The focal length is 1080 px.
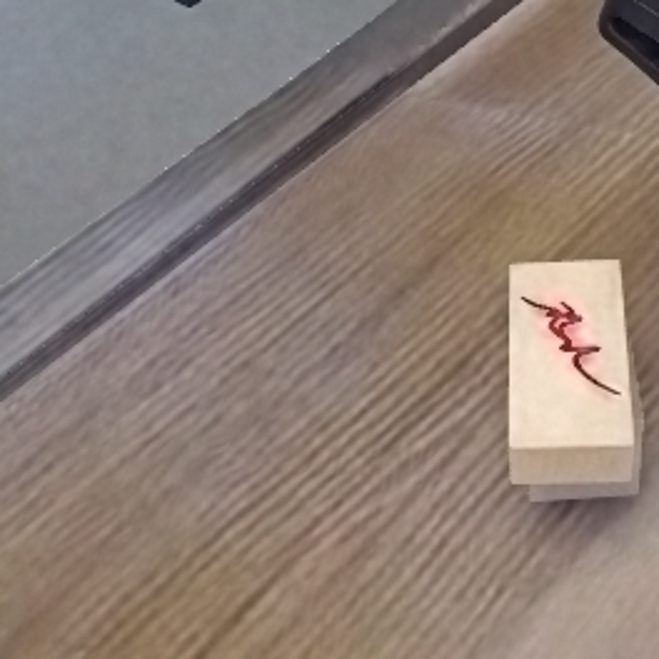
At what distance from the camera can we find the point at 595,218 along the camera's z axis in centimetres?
35.5

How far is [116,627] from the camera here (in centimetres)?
27.7

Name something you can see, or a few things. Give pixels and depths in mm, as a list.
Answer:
- flat wooden block (552,435): 237 mm

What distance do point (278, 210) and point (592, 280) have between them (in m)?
0.145

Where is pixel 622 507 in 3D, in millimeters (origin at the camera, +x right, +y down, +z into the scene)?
(77, 47, 274)

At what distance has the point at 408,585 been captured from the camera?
0.269 metres

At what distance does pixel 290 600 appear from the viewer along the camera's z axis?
0.273m

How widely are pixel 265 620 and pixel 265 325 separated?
10.6cm

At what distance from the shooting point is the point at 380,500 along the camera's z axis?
0.290 m

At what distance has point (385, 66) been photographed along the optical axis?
1.375 ft

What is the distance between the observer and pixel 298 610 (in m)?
0.270

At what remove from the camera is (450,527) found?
0.279 meters

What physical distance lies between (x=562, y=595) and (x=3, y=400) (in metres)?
0.181

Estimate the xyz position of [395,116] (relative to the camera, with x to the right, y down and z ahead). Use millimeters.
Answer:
(25, -78, 412)

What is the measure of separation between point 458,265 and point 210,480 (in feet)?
0.351
